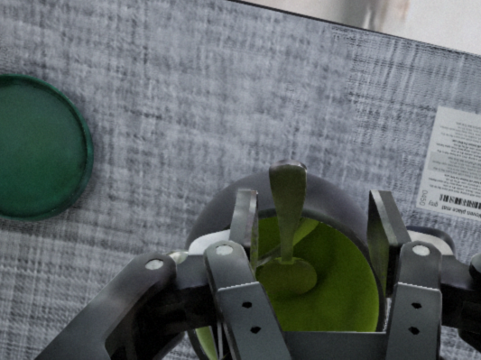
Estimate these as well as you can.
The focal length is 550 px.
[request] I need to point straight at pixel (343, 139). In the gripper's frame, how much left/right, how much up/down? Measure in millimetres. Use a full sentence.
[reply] To line the gripper up with pixel (343, 139) in its own frame, it should move 26 millimetres right and 26 millimetres down.
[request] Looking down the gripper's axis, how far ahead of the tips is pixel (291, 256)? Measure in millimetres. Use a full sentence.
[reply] Pixel (291, 256) lies ahead of the gripper tips, along the gripper axis, by 44 millimetres.
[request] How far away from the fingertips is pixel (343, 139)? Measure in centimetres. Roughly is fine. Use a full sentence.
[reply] The distance separating pixel (343, 139) from the fingertips is 14 centimetres.
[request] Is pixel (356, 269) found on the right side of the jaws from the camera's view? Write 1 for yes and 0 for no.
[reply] 1
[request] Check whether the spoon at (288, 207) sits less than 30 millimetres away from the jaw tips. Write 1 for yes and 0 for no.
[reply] 1
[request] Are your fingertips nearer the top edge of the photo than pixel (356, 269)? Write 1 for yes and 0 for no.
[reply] 1.
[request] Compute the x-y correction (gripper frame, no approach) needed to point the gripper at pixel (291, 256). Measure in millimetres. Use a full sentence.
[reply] In the tool frame, pointing the fingers straight at pixel (291, 256) calls for a shift of 7 millimetres left and 50 millimetres down.
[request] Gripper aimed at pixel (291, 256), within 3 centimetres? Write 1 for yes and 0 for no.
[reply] 0
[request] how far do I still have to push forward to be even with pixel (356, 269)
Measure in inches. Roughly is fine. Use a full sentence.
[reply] The forward offset of pixel (356, 269) from the gripper's fingertips along the gripper's pointing direction is 3 inches.
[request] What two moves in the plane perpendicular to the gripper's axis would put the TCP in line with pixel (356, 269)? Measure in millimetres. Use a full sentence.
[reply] The alignment correction needed for pixel (356, 269) in gripper coordinates is 32 millimetres right and 86 millimetres down.
